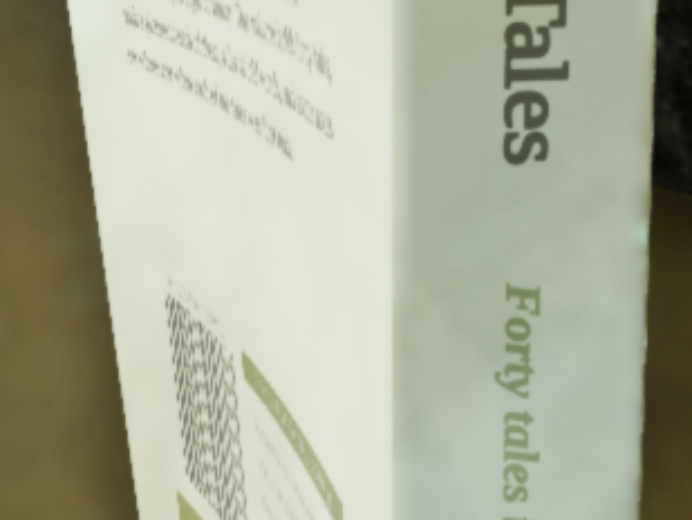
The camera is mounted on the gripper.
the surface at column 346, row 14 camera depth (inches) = 5.3
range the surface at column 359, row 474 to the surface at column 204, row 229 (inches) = 2.6
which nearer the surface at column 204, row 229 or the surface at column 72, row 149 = surface at column 204, row 229
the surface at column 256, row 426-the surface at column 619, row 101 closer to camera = surface at column 619, row 101
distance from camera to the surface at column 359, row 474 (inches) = 5.6
